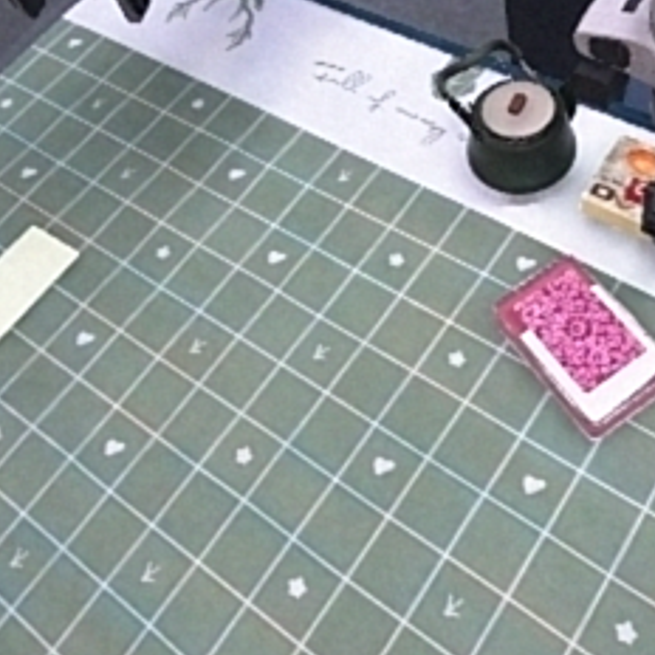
camera range to the dark green kettle at x=501, y=167 - 0.701 metres.
range the spot at x=117, y=148 to the dark green kettle at x=501, y=167 - 0.395 metres.
the cream bookmark at x=26, y=266 distance to camera - 0.828 metres.
camera-to-round kettle lid at x=503, y=108 distance - 0.692 metres.
the pink patterned packet at x=583, y=328 distance from viewpoint - 0.634 metres.
